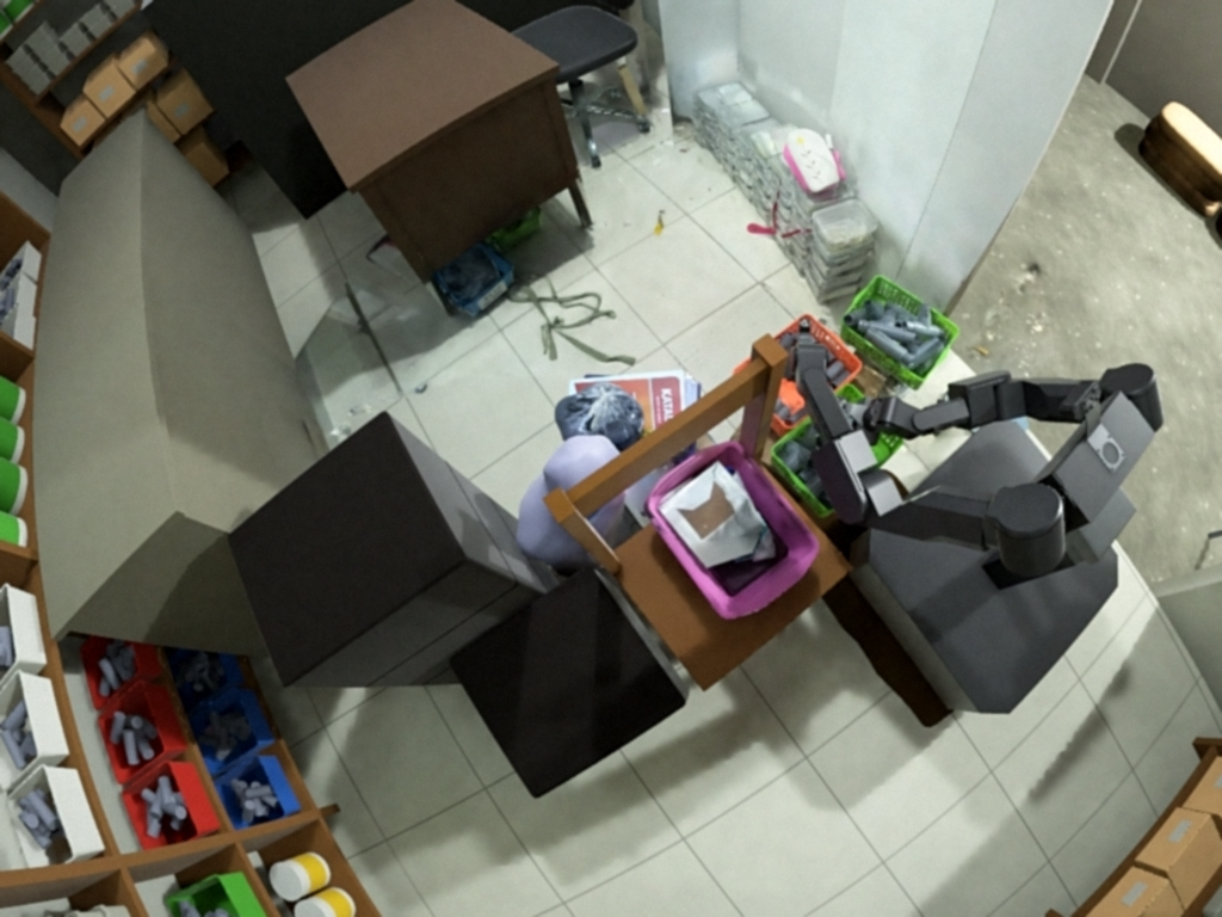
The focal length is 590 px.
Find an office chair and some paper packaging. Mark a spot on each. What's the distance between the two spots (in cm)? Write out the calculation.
Office chair: pixel (584, 48), depth ≈ 175.6 cm
Paper packaging: pixel (709, 522), depth ≈ 118.8 cm
Offset in the image plane ≈ 161.3 cm
Depth offset = 175.6 - 118.8 = 56.8 cm
Distance = √(offset in the image plane² + depth offset²) = √(161.3² + 56.8²) = 171.0 cm
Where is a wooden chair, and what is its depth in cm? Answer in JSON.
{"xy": [683, 603], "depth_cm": 121.9}
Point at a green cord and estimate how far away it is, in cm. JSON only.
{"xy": [624, 359], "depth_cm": 186.7}
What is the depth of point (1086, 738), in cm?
123.8
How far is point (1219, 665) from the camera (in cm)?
111.0
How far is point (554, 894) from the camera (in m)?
1.356
